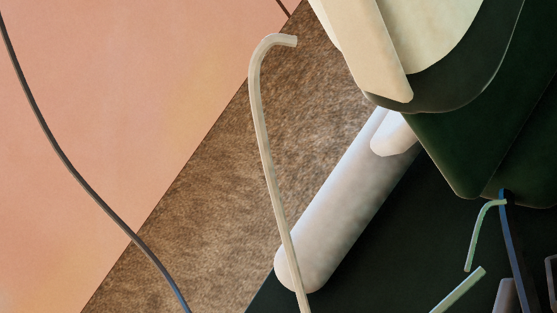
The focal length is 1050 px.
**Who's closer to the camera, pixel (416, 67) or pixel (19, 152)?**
pixel (416, 67)

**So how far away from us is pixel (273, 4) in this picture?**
2.20 m

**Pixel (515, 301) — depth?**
0.47 m

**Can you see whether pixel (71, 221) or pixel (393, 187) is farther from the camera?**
pixel (71, 221)

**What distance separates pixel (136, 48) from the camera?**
1.98 m

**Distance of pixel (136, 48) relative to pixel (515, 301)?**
1.57 m

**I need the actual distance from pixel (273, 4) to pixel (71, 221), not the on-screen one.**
0.64 m

